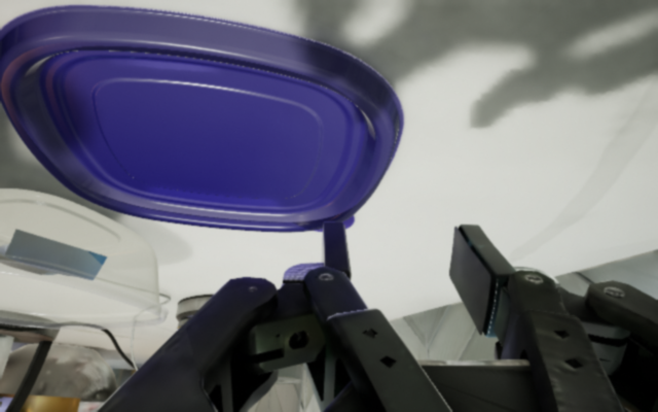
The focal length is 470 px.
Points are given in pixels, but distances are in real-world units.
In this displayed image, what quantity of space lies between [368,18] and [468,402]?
0.119 meters

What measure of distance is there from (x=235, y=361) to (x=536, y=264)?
0.322 metres

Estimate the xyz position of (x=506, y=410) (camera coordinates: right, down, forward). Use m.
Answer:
(0.032, 0.037, 0.085)

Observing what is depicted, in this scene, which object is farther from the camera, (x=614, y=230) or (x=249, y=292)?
(x=614, y=230)

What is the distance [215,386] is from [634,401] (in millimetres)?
101

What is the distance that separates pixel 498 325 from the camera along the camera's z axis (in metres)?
0.135

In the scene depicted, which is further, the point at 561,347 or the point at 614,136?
the point at 614,136

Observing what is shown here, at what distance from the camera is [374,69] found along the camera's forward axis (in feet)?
0.583

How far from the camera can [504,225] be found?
1.015 feet

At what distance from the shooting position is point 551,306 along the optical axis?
0.112 metres

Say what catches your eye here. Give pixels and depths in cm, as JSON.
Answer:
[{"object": "purple lid", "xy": [225, 104], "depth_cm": 19.8}, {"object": "clear lunch box", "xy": [57, 266], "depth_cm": 26.1}]

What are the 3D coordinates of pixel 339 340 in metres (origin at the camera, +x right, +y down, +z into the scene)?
(0.002, 0.027, 0.095)

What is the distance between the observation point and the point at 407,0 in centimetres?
14.8

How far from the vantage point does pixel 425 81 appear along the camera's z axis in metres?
0.183

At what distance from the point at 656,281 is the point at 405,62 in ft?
0.931

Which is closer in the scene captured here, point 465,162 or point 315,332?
point 315,332

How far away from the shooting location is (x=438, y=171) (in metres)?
0.247

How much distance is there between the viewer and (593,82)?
7.10 inches
